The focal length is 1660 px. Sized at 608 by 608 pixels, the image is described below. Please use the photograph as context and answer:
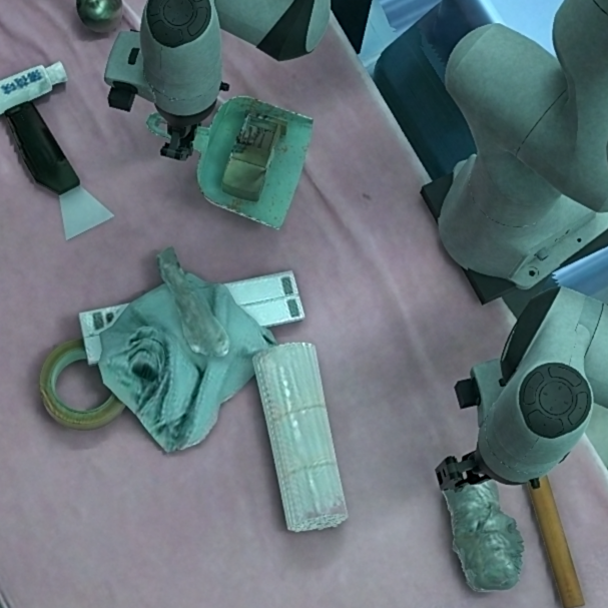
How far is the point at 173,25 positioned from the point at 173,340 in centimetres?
43.8

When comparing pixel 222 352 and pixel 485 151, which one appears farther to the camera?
pixel 222 352

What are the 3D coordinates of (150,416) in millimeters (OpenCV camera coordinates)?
(-186, 136, 2008)

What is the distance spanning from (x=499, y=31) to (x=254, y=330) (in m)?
0.495

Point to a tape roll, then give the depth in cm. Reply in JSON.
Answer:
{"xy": [72, 353], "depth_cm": 201.5}

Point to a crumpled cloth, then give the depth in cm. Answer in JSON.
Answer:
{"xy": [154, 345], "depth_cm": 199.9}

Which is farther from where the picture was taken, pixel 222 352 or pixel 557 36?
pixel 222 352

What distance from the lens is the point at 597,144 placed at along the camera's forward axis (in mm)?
1731

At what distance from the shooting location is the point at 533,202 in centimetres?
190.5

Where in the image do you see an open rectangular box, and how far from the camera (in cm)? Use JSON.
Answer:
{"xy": [260, 147], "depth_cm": 205.6}

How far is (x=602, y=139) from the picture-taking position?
172.8 cm

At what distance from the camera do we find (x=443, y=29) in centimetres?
231.8

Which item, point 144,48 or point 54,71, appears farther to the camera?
point 54,71

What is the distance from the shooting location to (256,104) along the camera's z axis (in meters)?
2.084

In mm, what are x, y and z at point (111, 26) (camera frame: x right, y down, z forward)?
(-253, -365, 2177)

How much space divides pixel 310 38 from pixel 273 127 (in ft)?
1.013

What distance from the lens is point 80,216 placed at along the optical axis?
210.5 centimetres

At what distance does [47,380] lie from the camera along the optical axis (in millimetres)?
2003

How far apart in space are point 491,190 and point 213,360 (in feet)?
1.313

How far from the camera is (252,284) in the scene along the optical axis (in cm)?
207.1
